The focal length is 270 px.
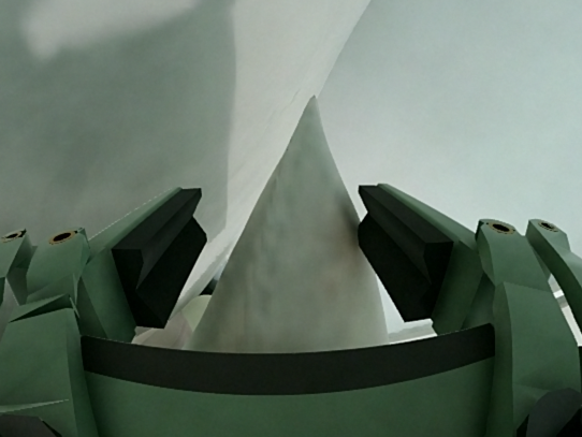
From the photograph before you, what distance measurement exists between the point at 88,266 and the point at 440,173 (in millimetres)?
568

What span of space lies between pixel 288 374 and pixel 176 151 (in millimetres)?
169

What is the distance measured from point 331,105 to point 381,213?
489 millimetres

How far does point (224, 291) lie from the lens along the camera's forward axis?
7.2 centimetres

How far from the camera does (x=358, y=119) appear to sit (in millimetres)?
498

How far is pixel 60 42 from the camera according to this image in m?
0.05

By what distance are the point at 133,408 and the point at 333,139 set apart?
583mm

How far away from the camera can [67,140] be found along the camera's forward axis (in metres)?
0.07

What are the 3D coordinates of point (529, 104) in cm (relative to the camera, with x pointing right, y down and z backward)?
(40.3, -19.2, -29.5)

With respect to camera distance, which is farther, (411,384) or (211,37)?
(211,37)

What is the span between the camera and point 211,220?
14.15 inches

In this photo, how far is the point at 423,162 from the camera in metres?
0.49

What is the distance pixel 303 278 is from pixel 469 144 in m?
0.49

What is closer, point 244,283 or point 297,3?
point 244,283

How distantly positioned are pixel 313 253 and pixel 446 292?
0.04 m

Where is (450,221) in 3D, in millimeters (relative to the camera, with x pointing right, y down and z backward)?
(40, 1, -59)

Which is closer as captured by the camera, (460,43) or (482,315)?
(482,315)

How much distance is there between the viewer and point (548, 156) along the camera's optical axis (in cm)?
32.2

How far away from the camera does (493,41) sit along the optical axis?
0.881 ft

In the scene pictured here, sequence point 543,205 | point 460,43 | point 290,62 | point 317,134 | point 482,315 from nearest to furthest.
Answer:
point 482,315
point 317,134
point 290,62
point 460,43
point 543,205

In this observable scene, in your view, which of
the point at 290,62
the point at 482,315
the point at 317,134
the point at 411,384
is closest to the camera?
the point at 411,384

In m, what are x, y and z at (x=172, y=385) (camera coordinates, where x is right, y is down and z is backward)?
(-0.011, 0.015, -0.019)

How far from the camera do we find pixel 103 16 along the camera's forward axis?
0.05 metres
